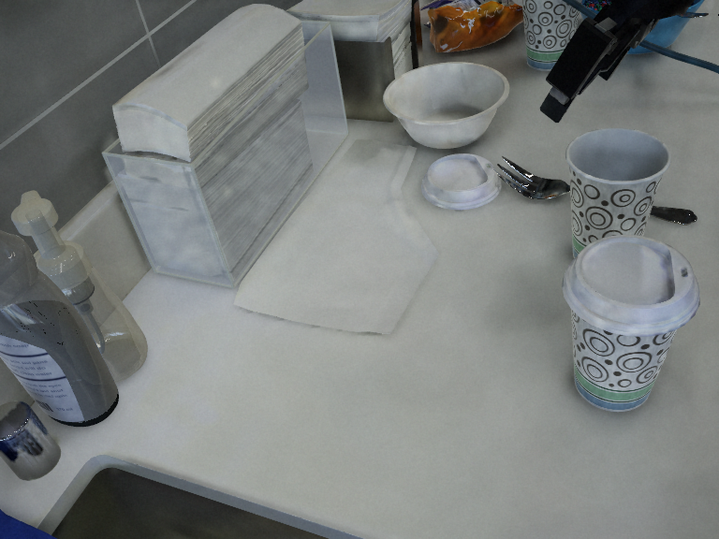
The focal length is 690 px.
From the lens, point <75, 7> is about 0.627 metres away.
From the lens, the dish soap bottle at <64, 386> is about 0.557 metres away.
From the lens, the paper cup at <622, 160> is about 0.650 metres away.
